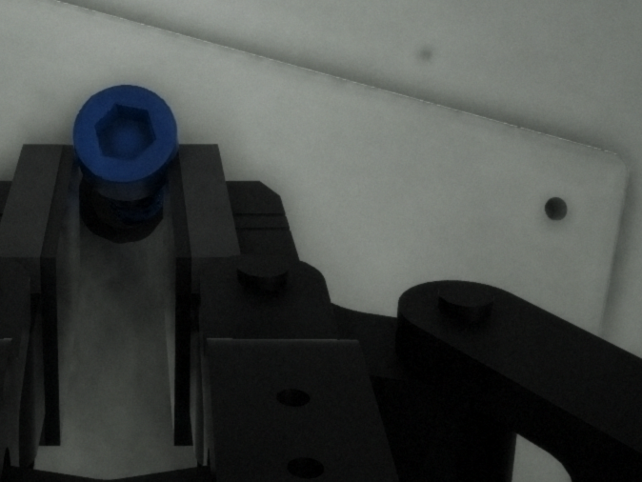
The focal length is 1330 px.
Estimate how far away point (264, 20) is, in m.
0.198
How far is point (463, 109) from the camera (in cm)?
20.1
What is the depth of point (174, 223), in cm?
14.3
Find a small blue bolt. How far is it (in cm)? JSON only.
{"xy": [121, 147], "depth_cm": 16.4}
